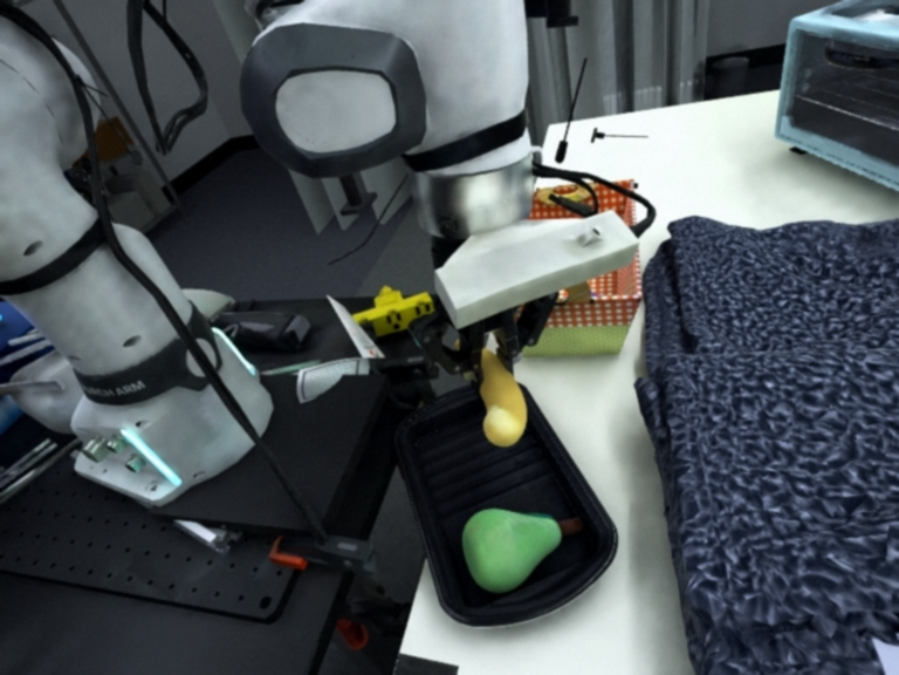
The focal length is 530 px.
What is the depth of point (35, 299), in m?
0.391
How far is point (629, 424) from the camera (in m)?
0.536
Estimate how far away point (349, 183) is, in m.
1.013
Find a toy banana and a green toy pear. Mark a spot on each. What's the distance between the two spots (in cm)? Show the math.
Toy banana: pixel (507, 433), depth: about 42.3 cm
Green toy pear: pixel (528, 536), depth: about 41.8 cm
Difference in the image plane: about 8.3 cm
Depth difference = 42.3 - 41.8 = 0.5 cm
Total distance = sqrt(difference in the image plane^2 + depth difference^2) = sqrt(8.3^2 + 0.5^2) = 8.3 cm
